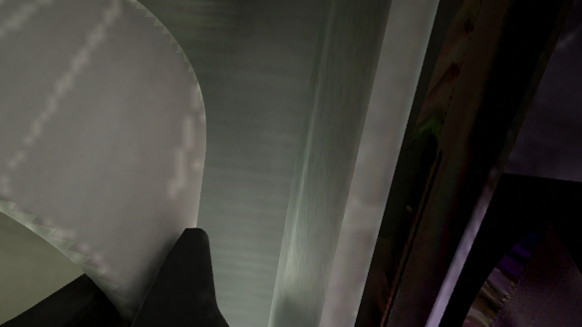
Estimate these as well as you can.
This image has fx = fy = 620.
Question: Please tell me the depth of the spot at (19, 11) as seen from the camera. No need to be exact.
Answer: 11 centimetres

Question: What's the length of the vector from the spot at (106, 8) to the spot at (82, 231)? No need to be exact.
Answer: 7 centimetres

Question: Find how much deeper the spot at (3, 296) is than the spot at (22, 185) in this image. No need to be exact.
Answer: 8 centimetres

